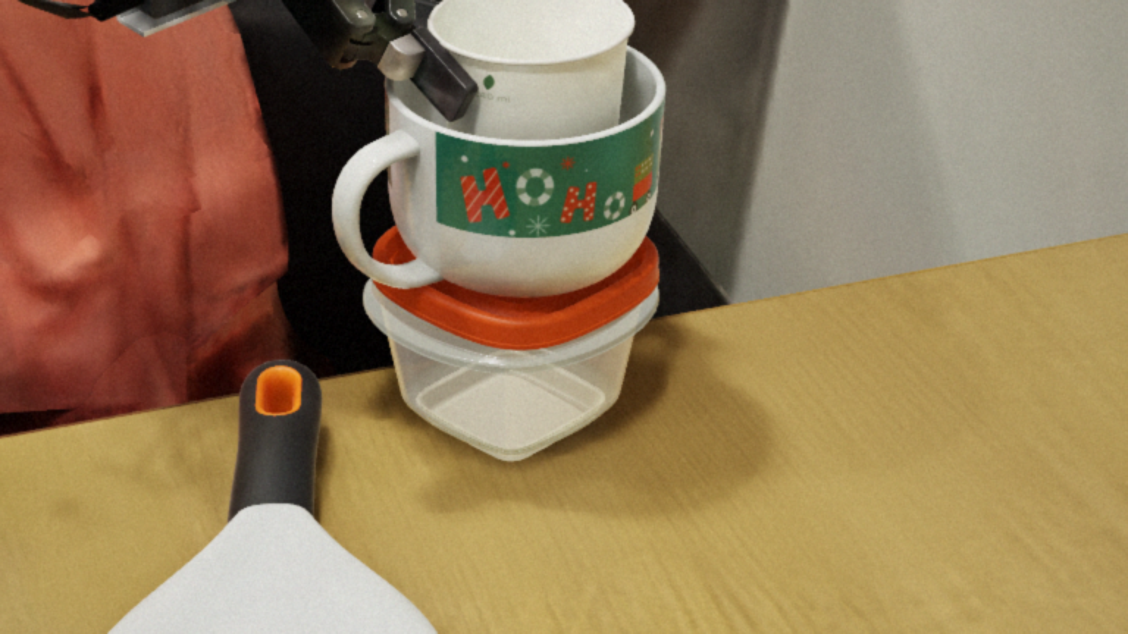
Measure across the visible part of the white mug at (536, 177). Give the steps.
Real size ~ 14.0 cm
Endpoints: (332, 203), (659, 162)
Size in the image = sqrt((659 - 332)**2 + (203 - 162)**2) = 330 px
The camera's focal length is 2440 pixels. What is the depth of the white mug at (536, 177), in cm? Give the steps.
Distance from the camera = focal length * real size / size in the image = 2440 * 14.0 / 330 = 103.5 cm
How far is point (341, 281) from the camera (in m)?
1.407
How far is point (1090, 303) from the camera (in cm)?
121.8
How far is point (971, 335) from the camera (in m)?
1.191
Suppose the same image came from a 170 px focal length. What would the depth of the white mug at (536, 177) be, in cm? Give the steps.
Distance from the camera = focal length * real size / size in the image = 170 * 14.0 / 330 = 7.2 cm
